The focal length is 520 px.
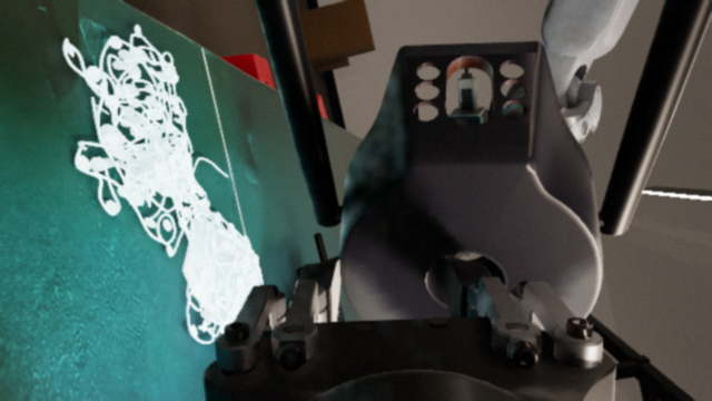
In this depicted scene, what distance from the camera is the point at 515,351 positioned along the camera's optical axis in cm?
11.2

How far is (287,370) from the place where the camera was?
0.12 meters

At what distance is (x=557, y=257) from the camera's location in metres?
0.20

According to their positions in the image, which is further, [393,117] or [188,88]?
[188,88]

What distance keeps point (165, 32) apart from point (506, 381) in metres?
0.51

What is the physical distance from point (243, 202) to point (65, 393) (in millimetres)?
368

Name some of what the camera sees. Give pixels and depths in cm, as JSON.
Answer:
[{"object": "dark grey housing", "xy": [385, 264], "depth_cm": 21.3}]

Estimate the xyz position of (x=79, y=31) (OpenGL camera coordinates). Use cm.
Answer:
(-20.0, 12.2, -37.4)

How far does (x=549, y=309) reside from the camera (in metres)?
0.13

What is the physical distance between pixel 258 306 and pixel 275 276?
0.57 metres

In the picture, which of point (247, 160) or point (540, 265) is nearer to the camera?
point (540, 265)

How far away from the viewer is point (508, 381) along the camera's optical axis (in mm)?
108

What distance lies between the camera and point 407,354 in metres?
0.12

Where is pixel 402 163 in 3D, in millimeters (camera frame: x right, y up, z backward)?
(17, 14, -191)

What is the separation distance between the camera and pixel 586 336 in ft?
0.37

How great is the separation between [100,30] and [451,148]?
338 millimetres

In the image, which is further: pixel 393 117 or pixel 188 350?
pixel 188 350

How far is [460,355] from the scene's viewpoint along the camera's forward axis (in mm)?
120
